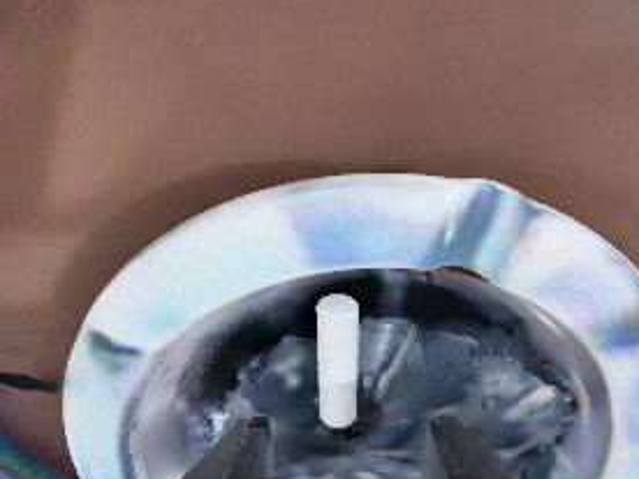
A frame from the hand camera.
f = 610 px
Depth of the white cigarette butt located at 343,399 from the viewer?
(A) 2.0 inches (B) 4.0 inches
Answer: (B)
What depth would a depth sensor at the camera report for pixel 431,207?
(A) 3.1 inches (B) 2.0 inches (C) 1.3 inches
Answer: (A)
Quick one: depth of pixel 610,392?
(A) 5.4 inches (B) 7.8 inches (C) 3.8 inches
Answer: (C)
Please tell me the depth of pixel 366,193 as seen from the camera.
(A) 5.4 inches (B) 1.8 inches (C) 3.1 inches (D) 1.1 inches
Answer: (C)
I want to know how far pixel 436,246 is from the camera.
(A) 3.2 inches (B) 5.4 inches
Answer: (A)
Next, the distance between pixel 436,246 and pixel 431,207. In inches, please.
Answer: 0.2 inches
